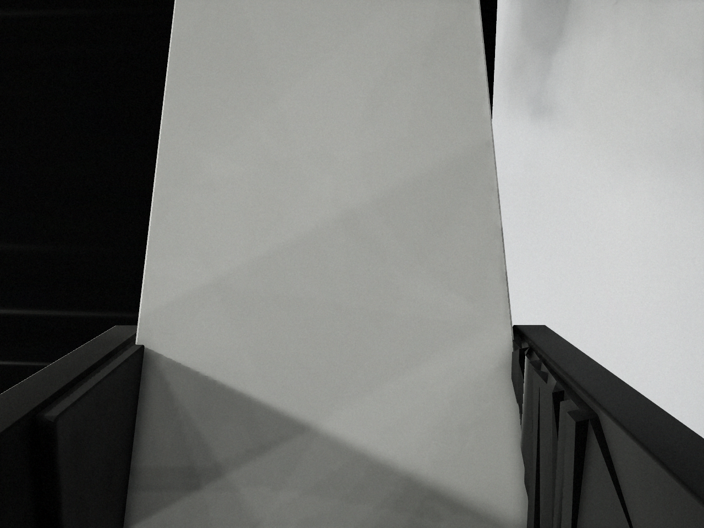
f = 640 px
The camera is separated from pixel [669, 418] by 7.8 centimetres.
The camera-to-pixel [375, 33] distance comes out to 13.9 centimetres.
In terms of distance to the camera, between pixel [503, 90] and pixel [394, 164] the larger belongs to pixel [503, 90].
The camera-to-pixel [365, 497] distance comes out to 10.5 centimetres.
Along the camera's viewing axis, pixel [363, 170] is 12.7 centimetres out.
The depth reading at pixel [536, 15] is 52.2 centimetres.
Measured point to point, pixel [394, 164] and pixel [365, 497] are 6.3 centimetres apart.
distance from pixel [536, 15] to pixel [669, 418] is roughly 51.0 centimetres
